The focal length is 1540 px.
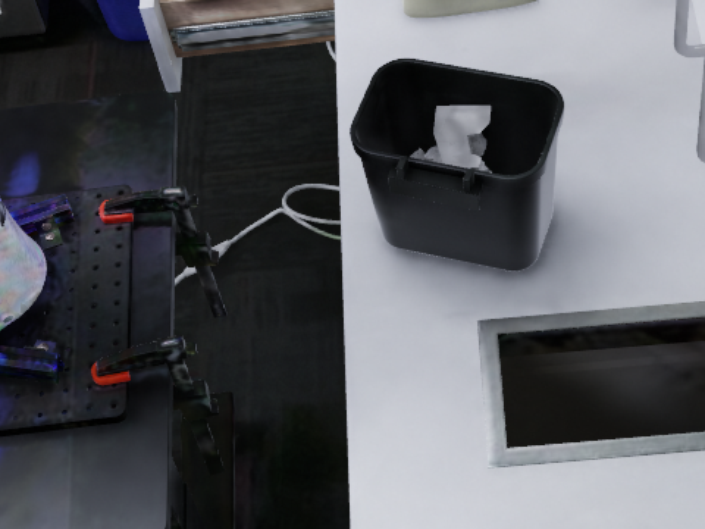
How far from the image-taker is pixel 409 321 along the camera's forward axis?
153.1 cm

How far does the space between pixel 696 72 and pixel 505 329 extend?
39.3 cm

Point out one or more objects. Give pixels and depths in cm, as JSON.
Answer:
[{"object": "black bin", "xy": [486, 234], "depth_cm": 150.3}]

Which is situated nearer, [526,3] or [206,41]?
[526,3]

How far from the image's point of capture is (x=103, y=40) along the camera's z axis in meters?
3.057

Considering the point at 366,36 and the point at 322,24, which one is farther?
the point at 322,24

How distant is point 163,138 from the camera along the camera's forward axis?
1790mm

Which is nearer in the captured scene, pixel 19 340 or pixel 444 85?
pixel 444 85

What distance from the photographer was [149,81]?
2.973m

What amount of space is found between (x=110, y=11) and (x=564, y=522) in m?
1.871

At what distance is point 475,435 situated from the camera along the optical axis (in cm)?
144.4

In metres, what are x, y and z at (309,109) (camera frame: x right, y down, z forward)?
(-0.081, -0.290, 2.878)

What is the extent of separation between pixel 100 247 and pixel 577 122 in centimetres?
53.7

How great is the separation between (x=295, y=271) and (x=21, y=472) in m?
1.152

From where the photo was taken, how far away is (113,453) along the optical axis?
1.546 metres

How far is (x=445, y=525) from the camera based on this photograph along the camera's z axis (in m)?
1.393

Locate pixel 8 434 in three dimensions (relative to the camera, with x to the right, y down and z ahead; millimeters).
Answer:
(-352, 173, 1570)

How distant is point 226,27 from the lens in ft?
6.521
